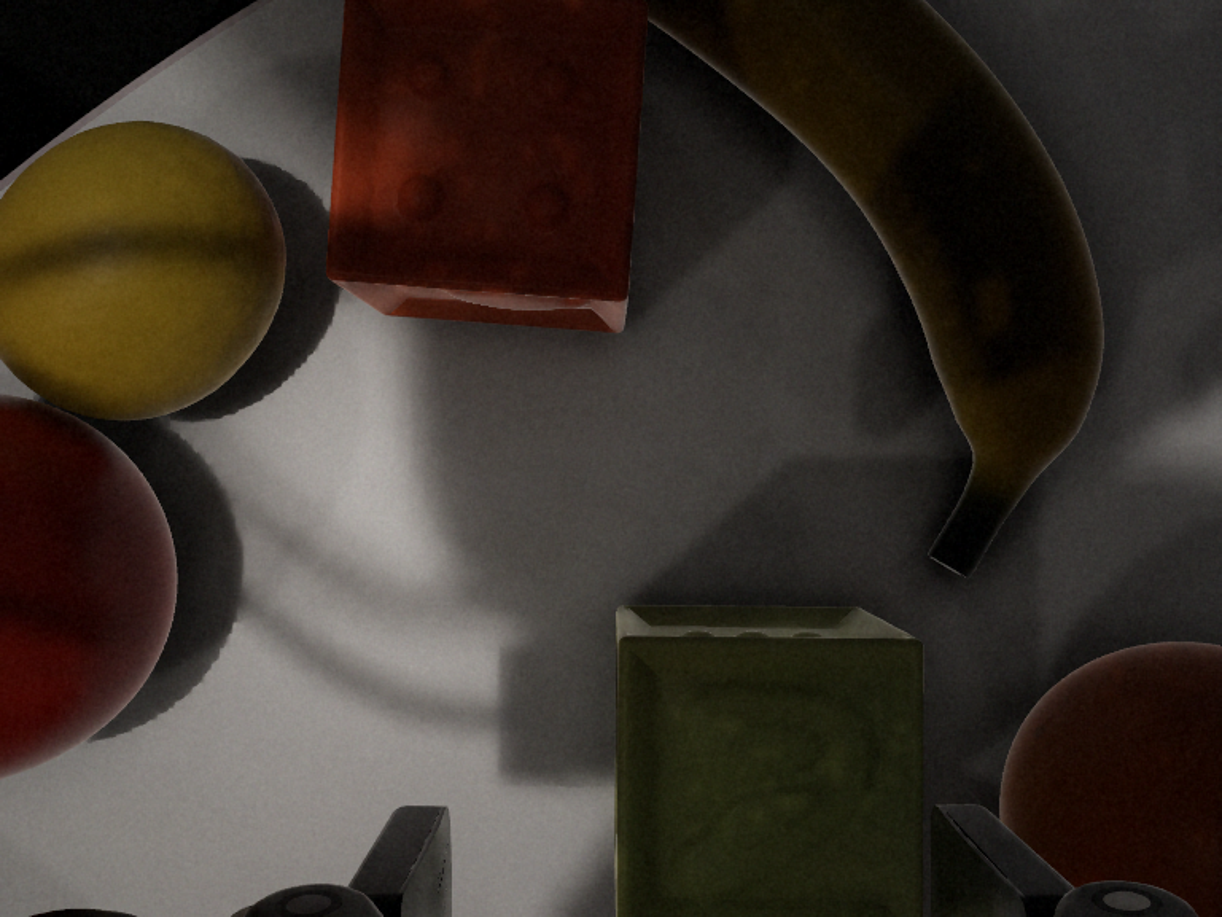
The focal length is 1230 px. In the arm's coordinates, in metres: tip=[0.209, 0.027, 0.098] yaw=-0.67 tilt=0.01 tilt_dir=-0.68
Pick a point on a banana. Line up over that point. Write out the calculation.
Banana: pixel (941, 174)
Where the gripper would land: (664, 764)
Offset right in the image ≈ 0.054 m
Offset up in the image ≈ 0.109 m
Image right, in the arm's axes = (cos(yaw), sin(yaw)) = (cos(-0.67), sin(-0.67)) = (0.784, -0.621)
Image up, in the arm's axes = (-sin(yaw), cos(yaw)) = (0.621, 0.784)
Move = offset right × image right + offset up × image up = 0.054 × (0.784, -0.621) + 0.109 × (0.621, 0.784) = (0.110, 0.052) m
New position = tip + move = (0.209, 0.027) + (0.110, 0.052) = (0.319, 0.079) m
Distance to move = √(0.110² + 0.052²) = 0.122 m
Already lined up (within 0.02 m)? 0.122 ≥ 0.02, so no
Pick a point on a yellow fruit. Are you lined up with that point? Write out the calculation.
Yellow fruit: pixel (150, 266)
Where the gripper would land: (664, 764)
Offset right in the image ≈ -0.091 m
Offset up in the image ≈ 0.089 m
Image right, in the arm's axes = (cos(yaw), sin(yaw)) = (cos(-0.67), sin(-0.67)) = (0.784, -0.621)
Image up, in the arm's axes = (-sin(yaw), cos(yaw)) = (0.621, 0.784)
Move = offset right × image right + offset up × image up = -0.091 × (0.784, -0.621) + 0.089 × (0.621, 0.784) = (-0.016, 0.126) m
New position = tip + move = (0.209, 0.027) + (-0.016, 0.126) = (0.193, 0.153) m
Distance to move = √((-0.016)² + 0.126²) = 0.127 m
Lined up (within 0.02 m)? 0.127 ≥ 0.02, so no
